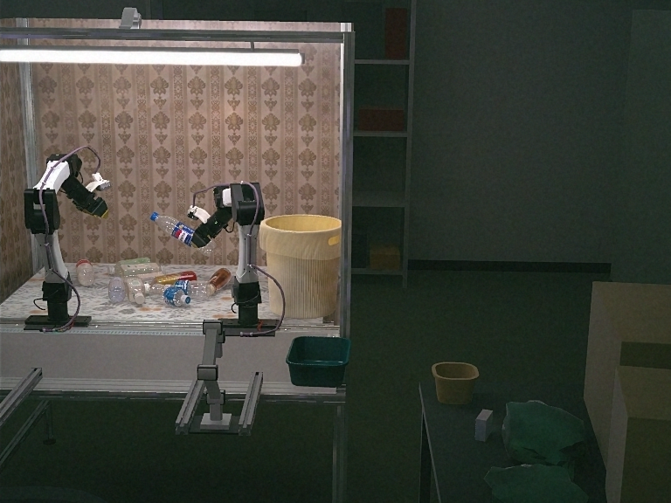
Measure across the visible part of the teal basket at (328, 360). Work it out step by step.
Physical span ~ 17.0 cm
Edge pixels: (285, 360), (348, 363)
Span in the image = sqrt((348 - 285)**2 + (363 - 360)**2) = 63 px
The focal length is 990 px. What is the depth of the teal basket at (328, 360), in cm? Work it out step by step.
Distance from the camera = focal length * physical span / span in the image = 990 * 17.0 / 63 = 267.1 cm
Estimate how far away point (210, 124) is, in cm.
381.6
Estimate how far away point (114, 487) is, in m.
3.758
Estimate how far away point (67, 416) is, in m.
4.382
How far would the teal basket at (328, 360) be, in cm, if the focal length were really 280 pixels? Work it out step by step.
Distance from the camera = focal length * physical span / span in the image = 280 * 17.0 / 63 = 75.6 cm
